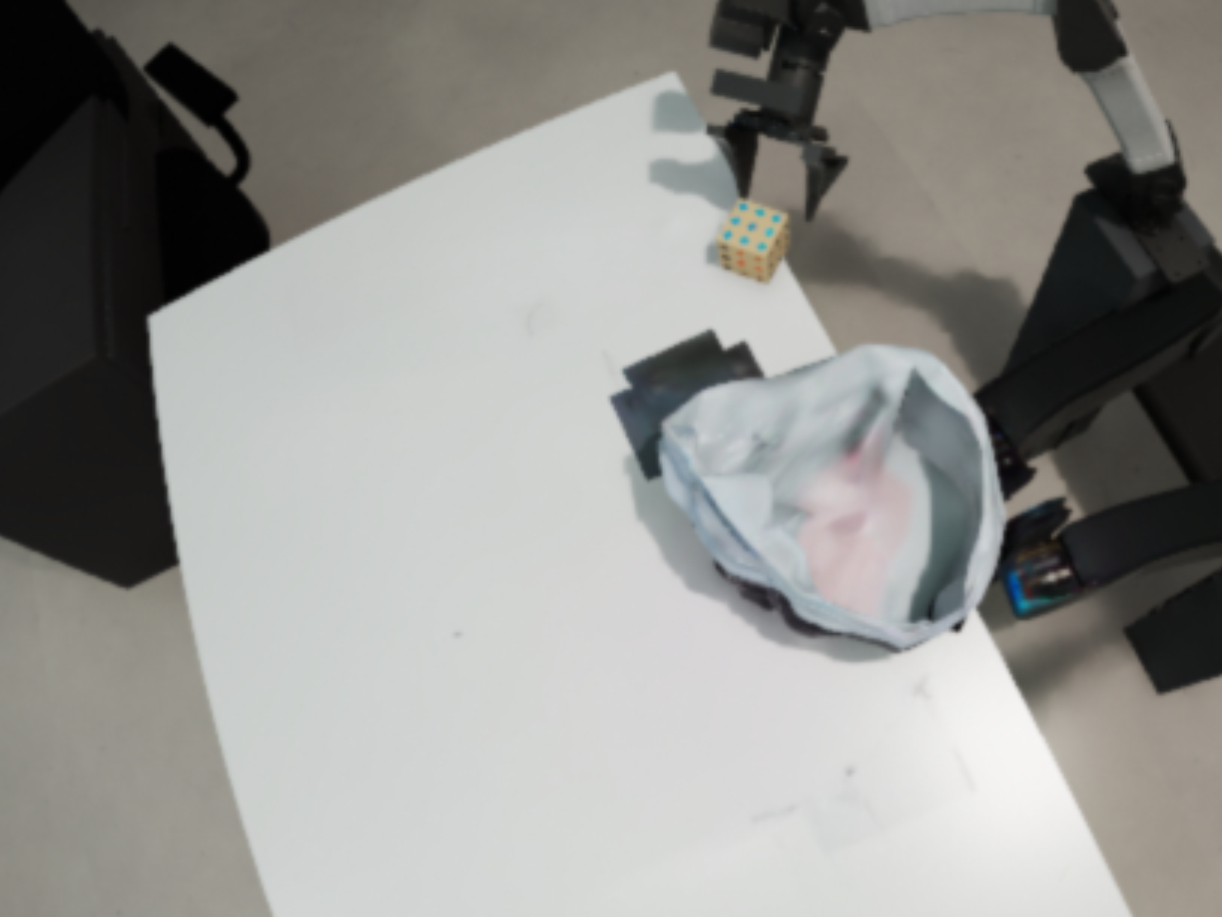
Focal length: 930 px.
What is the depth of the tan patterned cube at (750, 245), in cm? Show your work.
Actual size ≈ 7.8 cm
Endpoints: (741, 275), (764, 207)
Size in pixels = √((764 − 741)² + (275 − 207)²) = 72 px
Distance from the camera = focal length × actual size ÷ size in pixels = 930 × 7.8 ÷ 72 = 100.8 cm
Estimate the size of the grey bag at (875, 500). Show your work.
Actual size ≈ 25.7 cm
Endpoints: (707, 547), (997, 467)
Size in pixels = √((997 − 707)² + (547 − 467)²) = 301 px
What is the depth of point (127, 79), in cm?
148.5
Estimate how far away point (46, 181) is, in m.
1.268
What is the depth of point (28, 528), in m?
1.337
